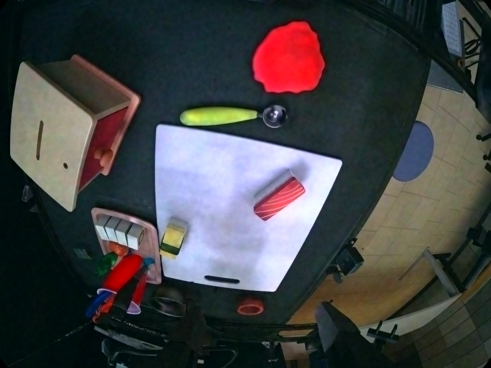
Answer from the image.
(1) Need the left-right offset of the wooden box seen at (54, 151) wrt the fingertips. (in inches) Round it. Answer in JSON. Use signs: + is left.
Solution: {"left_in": 9}
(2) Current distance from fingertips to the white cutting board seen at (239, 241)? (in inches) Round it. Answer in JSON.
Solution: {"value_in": 10}
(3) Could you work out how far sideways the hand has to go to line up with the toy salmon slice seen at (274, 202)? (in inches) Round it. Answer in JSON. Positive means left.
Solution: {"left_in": -1}
